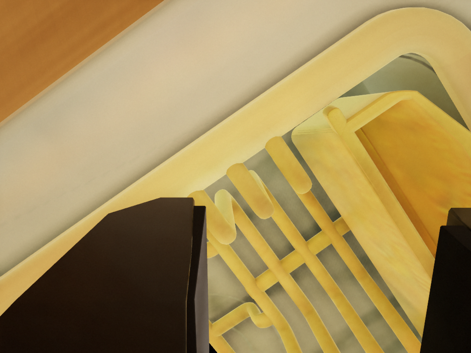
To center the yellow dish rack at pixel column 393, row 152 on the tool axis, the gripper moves 2.5cm right and 0.3cm up.
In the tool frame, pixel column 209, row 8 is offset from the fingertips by 1.6cm left, 3.6cm up and 2.7cm forward.
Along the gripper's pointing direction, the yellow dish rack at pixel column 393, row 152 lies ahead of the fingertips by 4.7cm.
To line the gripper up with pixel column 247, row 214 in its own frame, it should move 0.8cm left and 2.5cm down.
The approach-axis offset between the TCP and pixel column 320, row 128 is 3.1cm.
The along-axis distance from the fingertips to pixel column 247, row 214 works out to 7.3cm.
